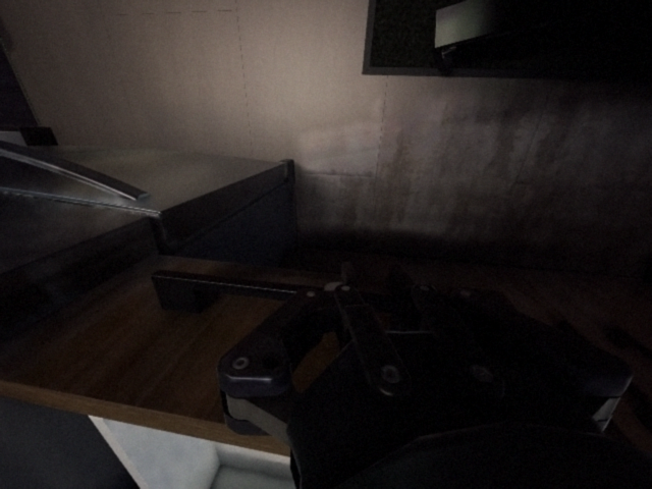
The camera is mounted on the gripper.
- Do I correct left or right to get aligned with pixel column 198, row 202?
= left
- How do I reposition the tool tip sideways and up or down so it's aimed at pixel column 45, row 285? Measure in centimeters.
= left 26.2, down 1.9
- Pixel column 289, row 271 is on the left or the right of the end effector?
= left
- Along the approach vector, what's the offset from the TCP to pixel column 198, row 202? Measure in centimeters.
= 21.8
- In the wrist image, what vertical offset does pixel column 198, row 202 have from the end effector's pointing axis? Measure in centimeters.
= up 2.2
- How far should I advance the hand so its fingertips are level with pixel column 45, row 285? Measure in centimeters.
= 2.2
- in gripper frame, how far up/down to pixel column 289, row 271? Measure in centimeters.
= down 3.3
